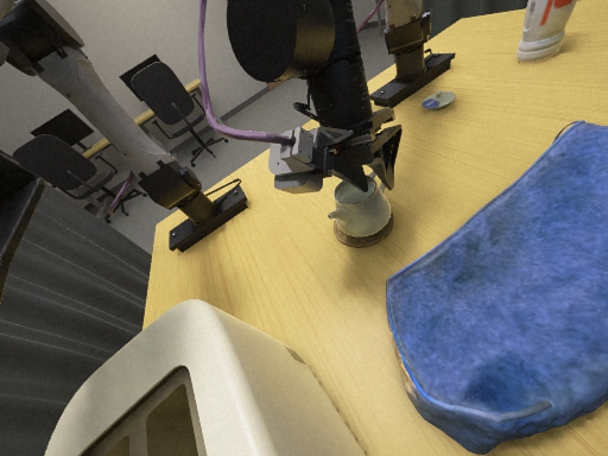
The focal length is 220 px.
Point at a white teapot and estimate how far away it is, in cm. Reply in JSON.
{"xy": [368, 215], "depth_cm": 30.8}
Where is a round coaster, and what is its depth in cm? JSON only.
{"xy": [353, 244], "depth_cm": 34.0}
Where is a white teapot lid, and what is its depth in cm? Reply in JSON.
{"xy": [447, 100], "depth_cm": 46.0}
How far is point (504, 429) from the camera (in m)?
0.136
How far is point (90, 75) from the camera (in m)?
0.348
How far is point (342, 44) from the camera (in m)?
0.192
